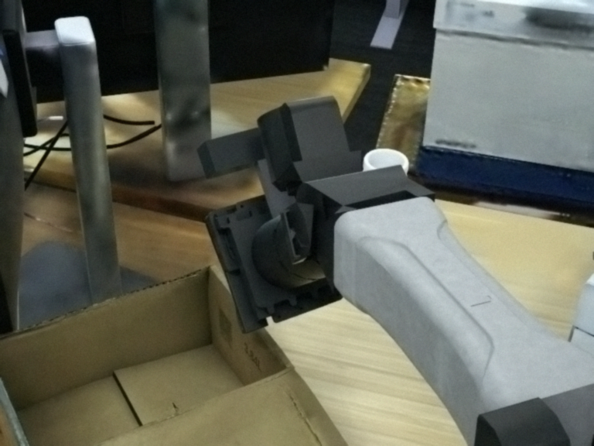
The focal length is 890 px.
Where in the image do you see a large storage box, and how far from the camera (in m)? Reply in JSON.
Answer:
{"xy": [486, 84], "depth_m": 1.342}

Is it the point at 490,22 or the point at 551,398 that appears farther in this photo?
the point at 490,22

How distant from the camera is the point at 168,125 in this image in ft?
4.040

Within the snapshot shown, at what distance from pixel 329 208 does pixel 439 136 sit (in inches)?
35.53

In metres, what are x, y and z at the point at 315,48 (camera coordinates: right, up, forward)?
(0.028, 0.269, 1.377)

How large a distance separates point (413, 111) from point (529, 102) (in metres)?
0.327

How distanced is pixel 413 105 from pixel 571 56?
0.414m

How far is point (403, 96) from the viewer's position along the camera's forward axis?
168.7 cm

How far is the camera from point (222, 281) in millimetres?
860

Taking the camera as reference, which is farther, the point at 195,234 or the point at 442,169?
the point at 442,169

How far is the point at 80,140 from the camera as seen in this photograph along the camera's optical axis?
37.65 inches

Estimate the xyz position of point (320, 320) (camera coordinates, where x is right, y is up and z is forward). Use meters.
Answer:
(0.026, -0.107, 0.981)

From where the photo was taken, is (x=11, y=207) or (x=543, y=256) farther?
(x=543, y=256)

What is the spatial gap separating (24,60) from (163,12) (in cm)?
29.6

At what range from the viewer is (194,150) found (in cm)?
126.7

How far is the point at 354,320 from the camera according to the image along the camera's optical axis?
983 mm

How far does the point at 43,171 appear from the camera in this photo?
1.309 m

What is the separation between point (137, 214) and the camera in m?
1.276
